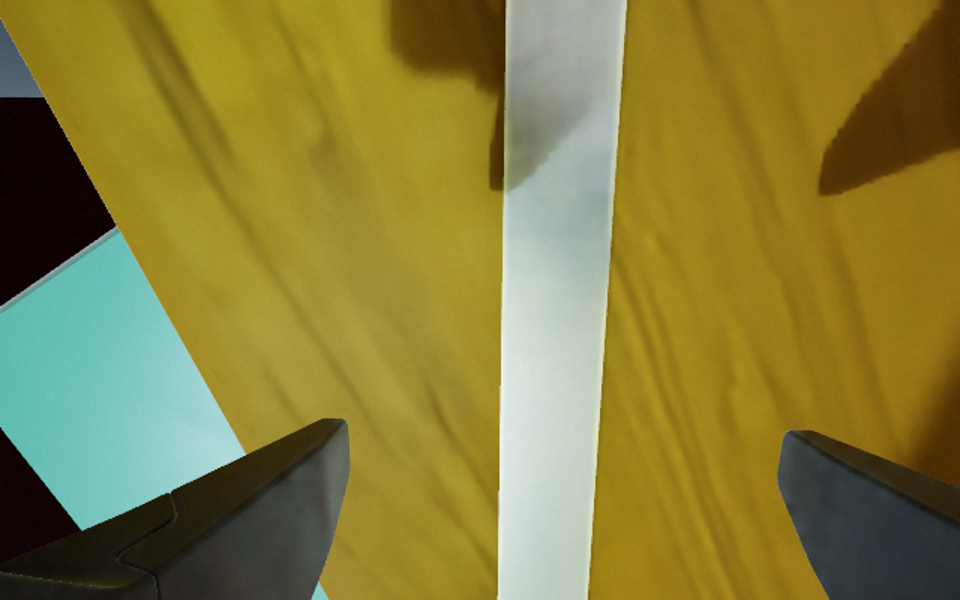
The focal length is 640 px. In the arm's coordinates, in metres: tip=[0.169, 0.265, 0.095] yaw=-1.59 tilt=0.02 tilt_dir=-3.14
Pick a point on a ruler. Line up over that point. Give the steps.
Ruler: pixel (543, 423)
Going straight down, the gripper lands at: (541, 334)
Error right in the picture ≈ 0.001 m
Error up in the picture ≈ -0.025 m
Picture right, in the arm's axes = (cos(yaw), sin(yaw)) = (cos(-1.59), sin(-1.59)) = (-0.019, -1.000)
Picture up, in the arm's axes = (-sin(yaw), cos(yaw)) = (1.000, -0.019)
Move = error right · picture right + error up · picture up = 0.001 · (-0.019, -1.000) + (-0.025) · (1.000, -0.019) = (-0.025, -0.001) m
Goal = tip + move = (0.169, 0.265) + (-0.025, -0.001) = (0.144, 0.264) m
Distance to move = √((-0.025)² + (-0.001)²) = 0.025 m
Lined up already (within 0.02 m)? 0.025 ≥ 0.02, so no
